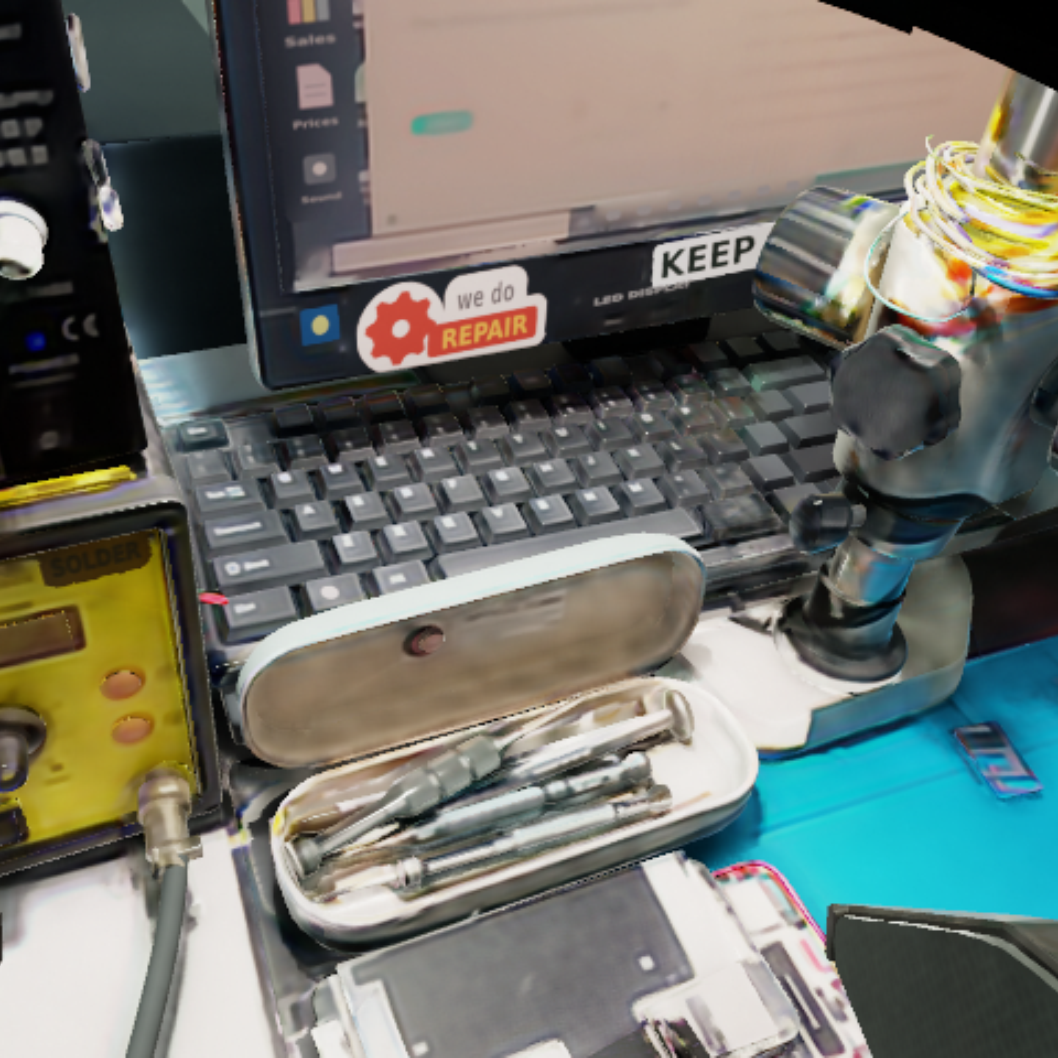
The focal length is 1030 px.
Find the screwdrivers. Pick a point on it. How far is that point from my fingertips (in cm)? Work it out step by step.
Where the fingertips would meet: pixel (427, 930), depth: about 10.5 cm
Screwdrivers: pixel (657, 792), depth: about 33.3 cm
Forward = object depth - fingertip depth = 33.3 - 10.5 = 22.8 cm
Right of the fingertips: about 7.4 cm
Down from the fingertips: about 4.4 cm
Straight-line distance = sqrt(forward^2 + right^2 + down^2) = sqrt(22.8^2 + 7.4^2 + 4.4^2) = 24.4 cm
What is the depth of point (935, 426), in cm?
27.7
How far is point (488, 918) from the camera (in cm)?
30.4
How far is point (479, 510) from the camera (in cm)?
39.1
